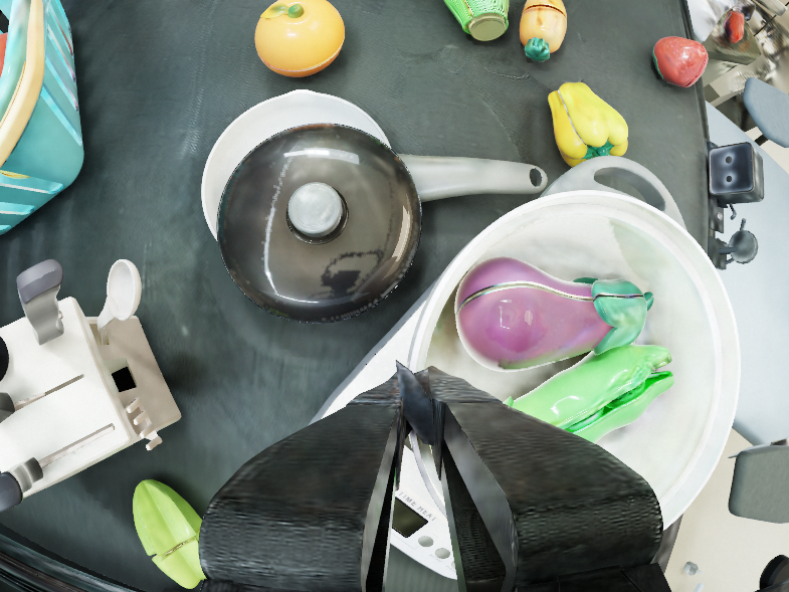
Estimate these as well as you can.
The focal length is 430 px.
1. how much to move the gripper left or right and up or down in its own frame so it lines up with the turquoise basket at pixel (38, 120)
left: 212 millimetres; up: 101 millimetres
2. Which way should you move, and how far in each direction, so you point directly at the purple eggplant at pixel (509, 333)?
right: 28 millimetres; up: 10 millimetres
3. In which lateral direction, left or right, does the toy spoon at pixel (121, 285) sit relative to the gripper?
left
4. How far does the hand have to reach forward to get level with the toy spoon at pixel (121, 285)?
around 71 millimetres
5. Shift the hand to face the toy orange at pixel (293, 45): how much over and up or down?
left: 70 millimetres; up: 122 millimetres
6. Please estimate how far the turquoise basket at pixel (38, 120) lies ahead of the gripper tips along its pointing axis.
around 93 millimetres
